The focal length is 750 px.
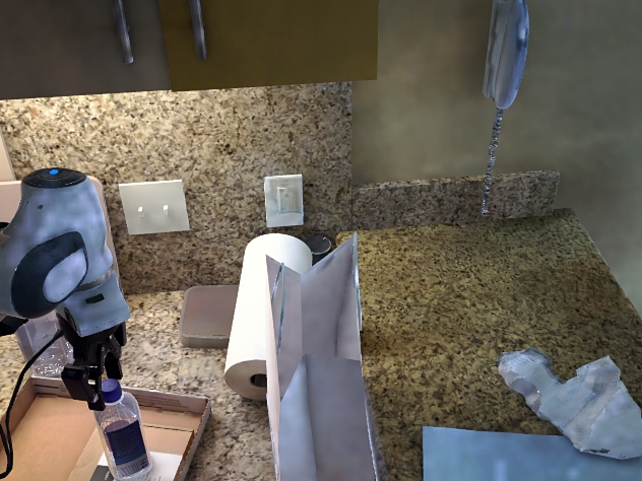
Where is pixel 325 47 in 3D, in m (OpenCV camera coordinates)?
(0.006, -0.250, 0.968)

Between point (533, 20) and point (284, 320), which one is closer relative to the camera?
point (284, 320)

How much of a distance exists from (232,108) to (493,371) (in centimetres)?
63.4

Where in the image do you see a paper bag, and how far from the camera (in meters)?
(295, 332), 1.078 meters

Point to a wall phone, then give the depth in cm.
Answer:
(515, 35), 122.2 cm

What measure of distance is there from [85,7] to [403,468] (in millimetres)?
736

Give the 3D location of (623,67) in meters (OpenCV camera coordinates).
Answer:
(0.564, -0.323, 1.384)

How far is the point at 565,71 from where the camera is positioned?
1376 millimetres

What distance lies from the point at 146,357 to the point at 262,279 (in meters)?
0.276

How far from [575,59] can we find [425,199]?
38.3cm

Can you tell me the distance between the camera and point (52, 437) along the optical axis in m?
1.260

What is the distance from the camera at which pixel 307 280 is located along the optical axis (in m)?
0.984

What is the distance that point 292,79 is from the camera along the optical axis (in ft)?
3.247

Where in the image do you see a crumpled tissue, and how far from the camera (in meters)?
(607,412), 1.059 meters

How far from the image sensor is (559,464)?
1.042 meters

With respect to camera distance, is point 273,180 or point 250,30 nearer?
point 250,30

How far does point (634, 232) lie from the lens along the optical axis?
1.625m

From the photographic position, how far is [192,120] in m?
1.336

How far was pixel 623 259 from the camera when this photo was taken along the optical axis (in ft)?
5.468

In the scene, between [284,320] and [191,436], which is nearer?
[284,320]
